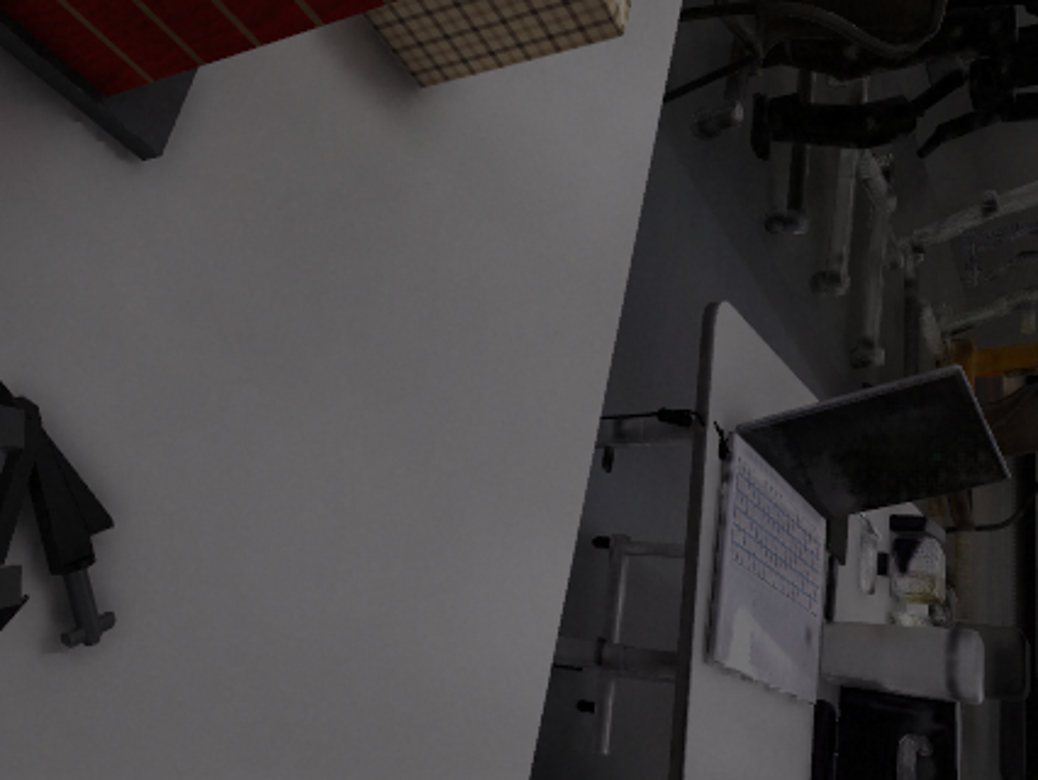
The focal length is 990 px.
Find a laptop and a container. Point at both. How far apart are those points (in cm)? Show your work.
Laptop: at (771, 581), depth: about 112.1 cm
Container: at (910, 552), depth: about 166.3 cm
Offset in the image plane: about 41.1 cm
Depth offset = 166.3 - 112.1 = 54.2 cm
Distance = sqrt(offset in the image plane^2 + depth offset^2) = sqrt(41.1^2 + 54.2^2) = 68.0 cm
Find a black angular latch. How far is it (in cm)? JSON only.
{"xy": [69, 496], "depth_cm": 28.6}
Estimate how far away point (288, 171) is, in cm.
37.8
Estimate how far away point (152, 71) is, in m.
0.282
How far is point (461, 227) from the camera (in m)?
0.474
